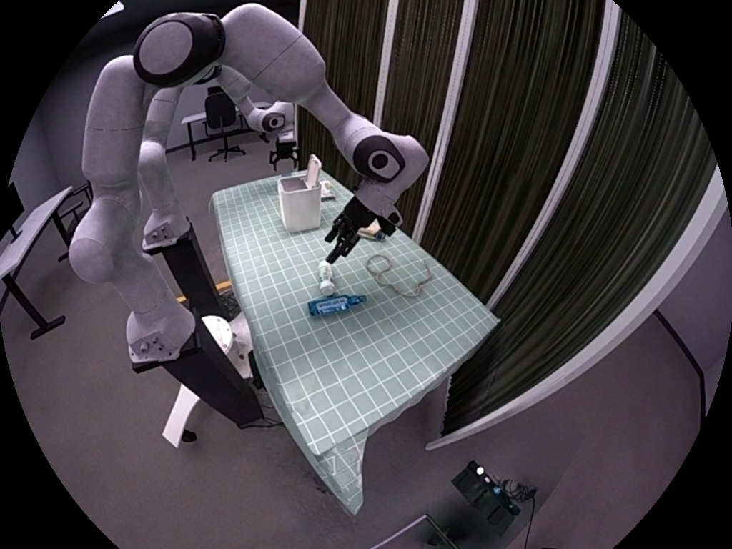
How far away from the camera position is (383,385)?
1.739 feet

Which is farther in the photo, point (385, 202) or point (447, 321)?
point (447, 321)

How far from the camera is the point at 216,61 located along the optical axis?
21.7cm

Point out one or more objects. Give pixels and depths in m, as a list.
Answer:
- white bin (297, 210): 0.834 m
- blue bottle (334, 301): 0.636 m

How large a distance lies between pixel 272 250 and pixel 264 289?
0.18m

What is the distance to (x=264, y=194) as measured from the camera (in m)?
1.09

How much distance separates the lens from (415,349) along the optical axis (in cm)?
60.6

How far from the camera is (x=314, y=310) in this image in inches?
24.33

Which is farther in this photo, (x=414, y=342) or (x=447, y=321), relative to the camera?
(x=447, y=321)

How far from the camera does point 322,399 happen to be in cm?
49.3

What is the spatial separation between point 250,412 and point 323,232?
0.84m

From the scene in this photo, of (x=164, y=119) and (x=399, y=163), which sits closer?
(x=399, y=163)

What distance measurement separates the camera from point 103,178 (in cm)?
21.3

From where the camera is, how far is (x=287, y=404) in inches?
18.63

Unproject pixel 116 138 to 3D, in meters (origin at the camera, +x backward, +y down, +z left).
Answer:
(-0.195, -0.192, 0.352)

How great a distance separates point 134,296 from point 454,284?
85.9 cm

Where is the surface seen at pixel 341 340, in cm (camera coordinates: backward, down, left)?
(-60.4, 16.1, 6.0)

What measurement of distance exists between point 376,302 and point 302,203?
0.42 meters
